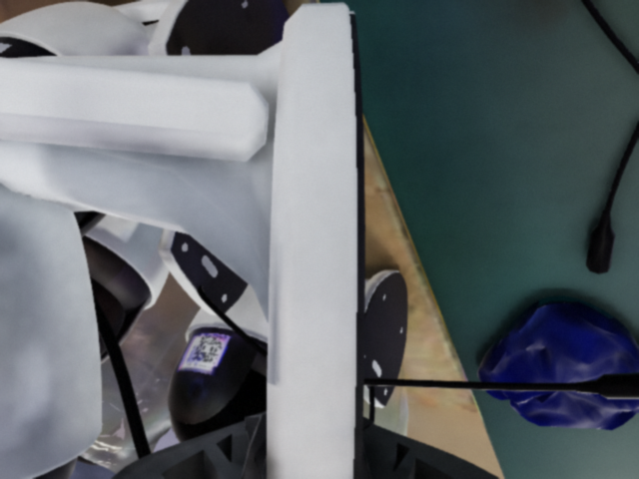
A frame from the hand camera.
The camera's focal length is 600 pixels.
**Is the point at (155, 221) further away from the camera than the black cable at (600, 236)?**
No.

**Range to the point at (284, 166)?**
About 3.5 inches.

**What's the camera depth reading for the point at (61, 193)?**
About 4.4 inches.

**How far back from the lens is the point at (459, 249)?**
About 17.6 inches.

